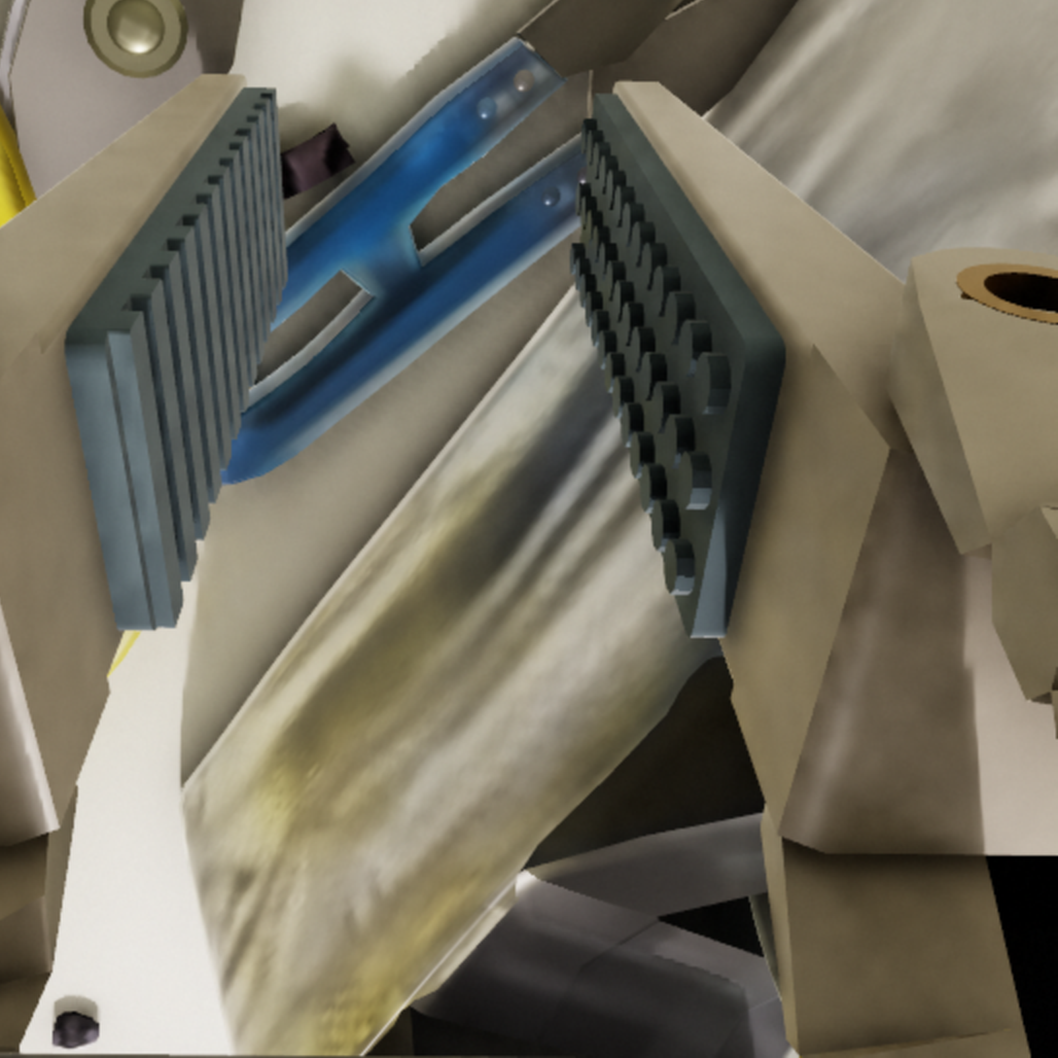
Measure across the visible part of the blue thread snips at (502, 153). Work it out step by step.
Real size: about 2.4 cm
Endpoints: (447, 87), (569, 235)
Size in pixels = sqrt((569 - 447)^2 + (235 - 87)^2) = 192 px
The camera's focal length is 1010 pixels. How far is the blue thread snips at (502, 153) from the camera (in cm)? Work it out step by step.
Depth = focal length * real size / size in pixels = 1010 * 2.4 / 192 = 12.6 cm
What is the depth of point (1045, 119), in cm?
9.2
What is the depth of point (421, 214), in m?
0.129
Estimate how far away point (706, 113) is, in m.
0.128
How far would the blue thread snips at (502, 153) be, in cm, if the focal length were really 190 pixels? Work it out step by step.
Depth = focal length * real size / size in pixels = 190 * 2.4 / 192 = 2.4 cm
